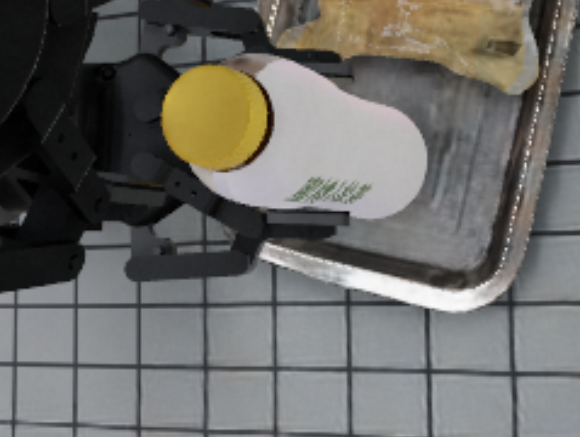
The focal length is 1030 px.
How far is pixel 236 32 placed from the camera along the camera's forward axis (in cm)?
49.0

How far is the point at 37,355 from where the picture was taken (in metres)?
0.69

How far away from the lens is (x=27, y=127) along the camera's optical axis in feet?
0.88

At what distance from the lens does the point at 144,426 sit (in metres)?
0.66

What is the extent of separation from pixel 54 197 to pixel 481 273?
0.32m

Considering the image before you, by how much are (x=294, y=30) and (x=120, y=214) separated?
0.998 feet

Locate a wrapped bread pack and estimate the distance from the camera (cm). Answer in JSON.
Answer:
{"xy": [450, 3], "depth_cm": 56.3}

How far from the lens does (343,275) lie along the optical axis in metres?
0.60

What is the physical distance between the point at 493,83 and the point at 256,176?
0.685 feet

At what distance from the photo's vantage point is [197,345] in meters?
0.65

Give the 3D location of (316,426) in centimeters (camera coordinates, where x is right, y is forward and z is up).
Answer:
(1.6, 62.0, -12.2)

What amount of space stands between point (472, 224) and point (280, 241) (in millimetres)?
114

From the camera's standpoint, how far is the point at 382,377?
60.6 centimetres

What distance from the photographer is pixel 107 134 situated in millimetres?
494

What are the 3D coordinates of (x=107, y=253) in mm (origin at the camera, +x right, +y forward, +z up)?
(-119, 679, -23)
